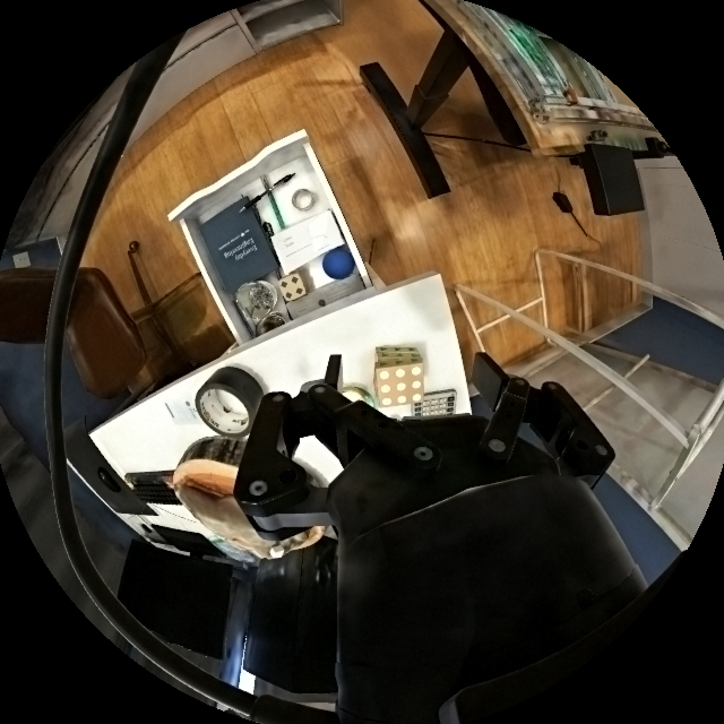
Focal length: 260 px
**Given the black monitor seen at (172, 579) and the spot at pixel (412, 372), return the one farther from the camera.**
the black monitor seen at (172, 579)

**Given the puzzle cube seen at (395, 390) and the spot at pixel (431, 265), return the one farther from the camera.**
the spot at pixel (431, 265)

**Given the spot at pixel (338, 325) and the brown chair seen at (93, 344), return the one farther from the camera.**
the brown chair seen at (93, 344)

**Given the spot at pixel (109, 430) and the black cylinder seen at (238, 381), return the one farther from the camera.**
the spot at pixel (109, 430)

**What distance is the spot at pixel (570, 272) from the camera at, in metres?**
around 0.991 metres

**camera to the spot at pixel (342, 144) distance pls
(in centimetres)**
around 76.4 centimetres

